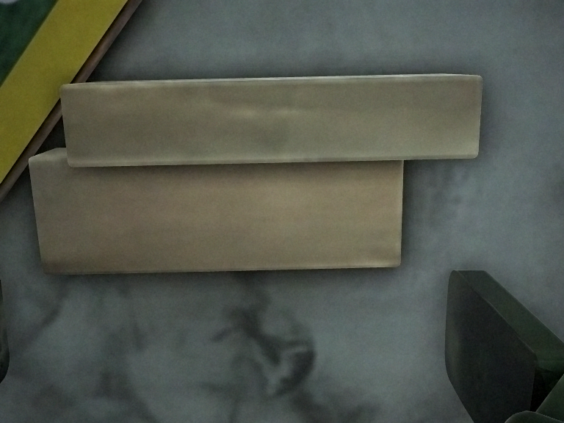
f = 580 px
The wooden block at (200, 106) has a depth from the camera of 0.102m.
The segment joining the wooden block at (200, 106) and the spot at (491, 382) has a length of 0.066m.
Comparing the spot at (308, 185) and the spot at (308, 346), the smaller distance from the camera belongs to the spot at (308, 185).
